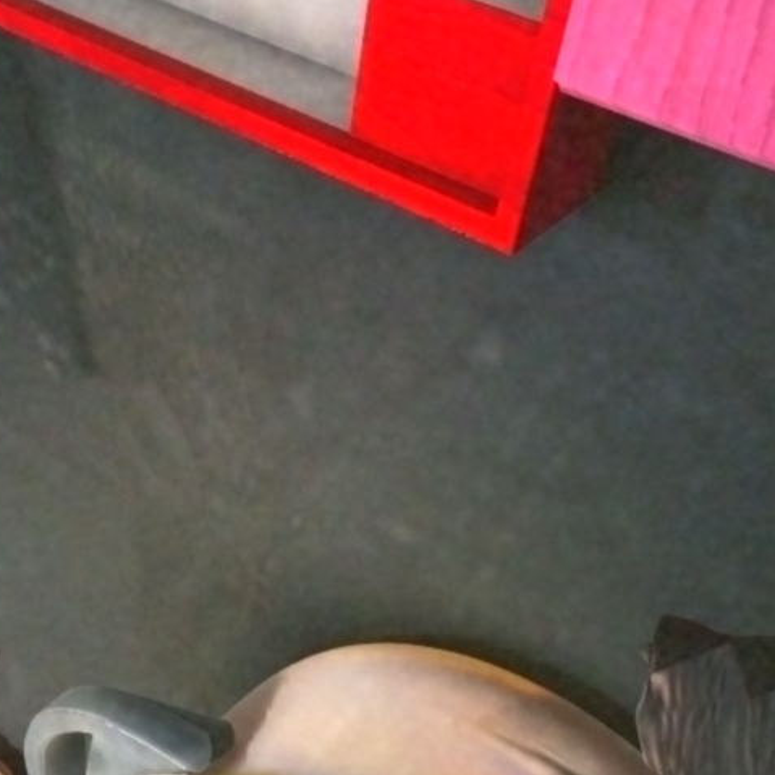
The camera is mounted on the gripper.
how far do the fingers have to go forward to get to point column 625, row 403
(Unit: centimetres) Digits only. 4.8
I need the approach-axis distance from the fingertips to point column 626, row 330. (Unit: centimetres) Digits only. 4.6
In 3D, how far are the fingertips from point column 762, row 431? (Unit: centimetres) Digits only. 6.7
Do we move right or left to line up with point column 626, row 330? right
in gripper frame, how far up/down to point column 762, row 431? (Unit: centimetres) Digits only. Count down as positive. -1.1
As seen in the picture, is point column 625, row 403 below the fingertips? no
